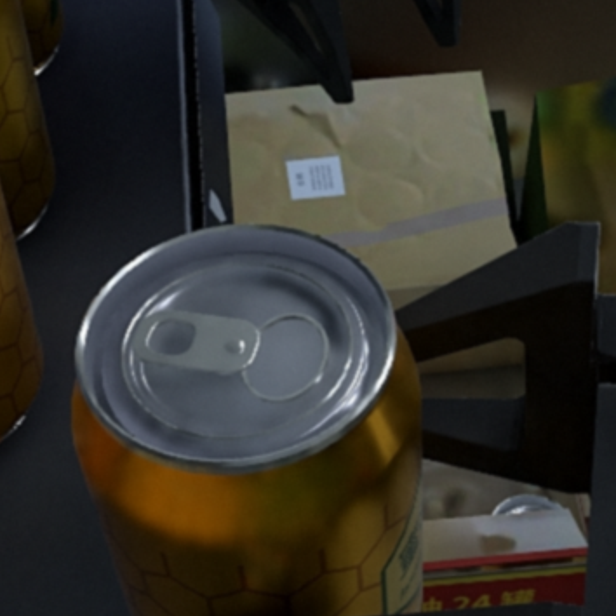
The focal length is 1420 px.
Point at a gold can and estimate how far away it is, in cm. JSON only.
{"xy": [277, 413], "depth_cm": 24.5}
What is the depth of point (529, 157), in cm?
184.4
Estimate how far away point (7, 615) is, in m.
0.357
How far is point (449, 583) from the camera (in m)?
1.001
